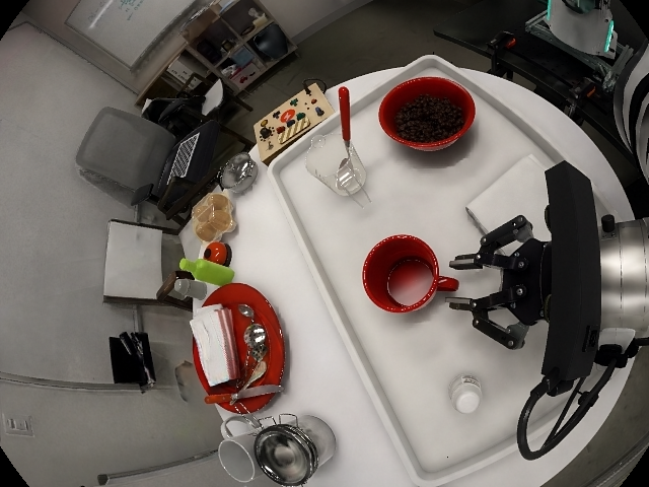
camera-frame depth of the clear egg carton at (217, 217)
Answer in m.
0.516 m.
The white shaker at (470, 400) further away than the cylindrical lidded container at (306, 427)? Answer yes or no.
No.
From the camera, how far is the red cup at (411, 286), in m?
0.356 m.
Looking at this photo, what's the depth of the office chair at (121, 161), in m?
1.170 m.
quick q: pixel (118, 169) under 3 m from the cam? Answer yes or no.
Yes.
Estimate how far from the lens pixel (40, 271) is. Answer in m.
0.619 m.
